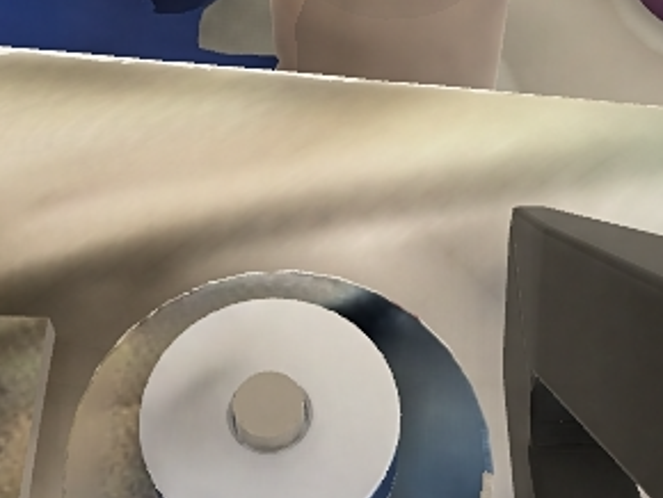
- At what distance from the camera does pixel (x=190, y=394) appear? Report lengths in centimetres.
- Roughly 11cm
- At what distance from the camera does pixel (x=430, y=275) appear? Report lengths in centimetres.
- Roughly 13cm
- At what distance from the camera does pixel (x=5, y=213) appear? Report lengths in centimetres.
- Roughly 13cm
